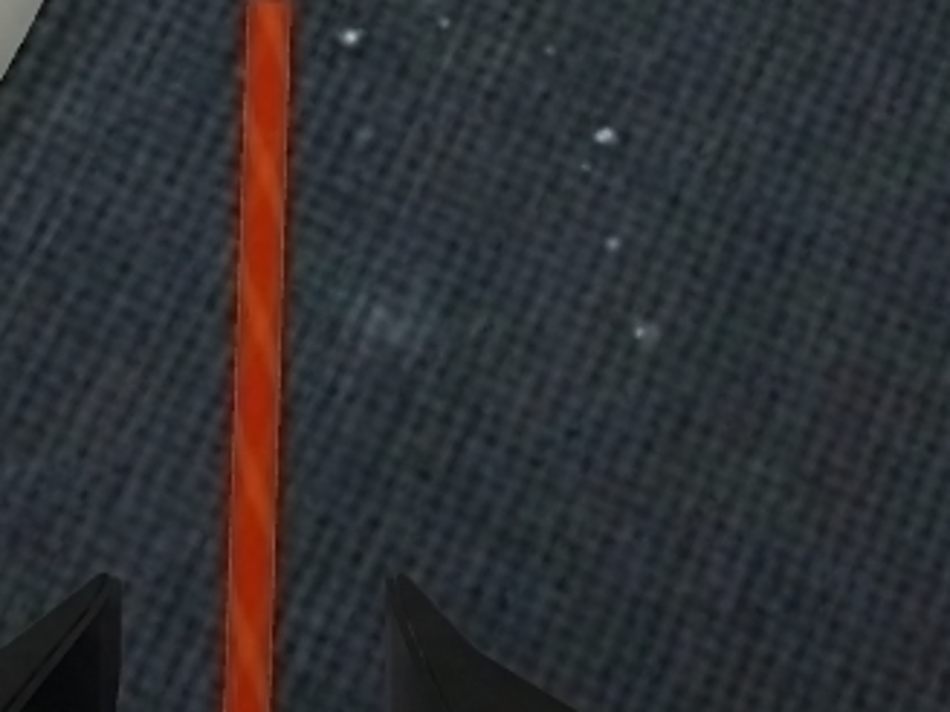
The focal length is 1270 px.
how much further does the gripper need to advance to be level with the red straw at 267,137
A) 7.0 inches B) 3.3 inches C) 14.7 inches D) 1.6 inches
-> B)
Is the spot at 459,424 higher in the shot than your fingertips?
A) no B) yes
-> B)
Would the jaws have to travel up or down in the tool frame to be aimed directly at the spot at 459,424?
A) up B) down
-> A)
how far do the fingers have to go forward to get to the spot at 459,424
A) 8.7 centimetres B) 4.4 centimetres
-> A)
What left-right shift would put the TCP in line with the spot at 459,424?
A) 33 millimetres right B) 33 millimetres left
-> A)
